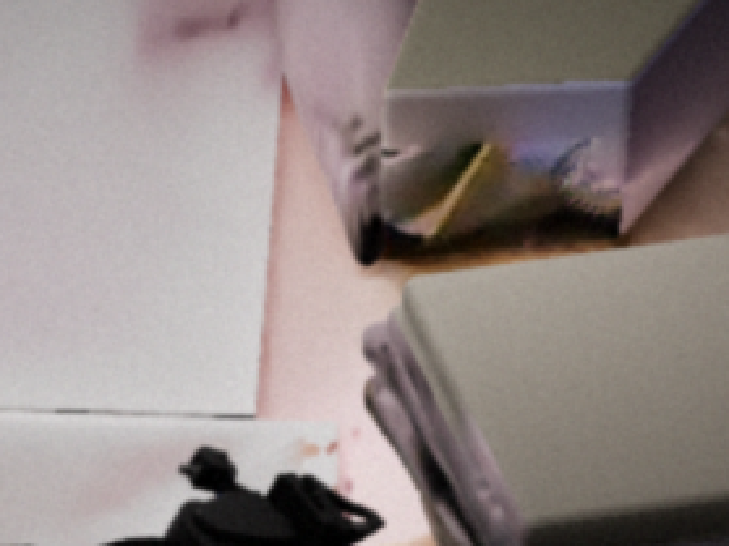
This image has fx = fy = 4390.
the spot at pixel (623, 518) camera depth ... 3.34 meters.
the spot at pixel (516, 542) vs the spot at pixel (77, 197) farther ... The spot at pixel (77, 197).
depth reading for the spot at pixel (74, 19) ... 4.43 meters.
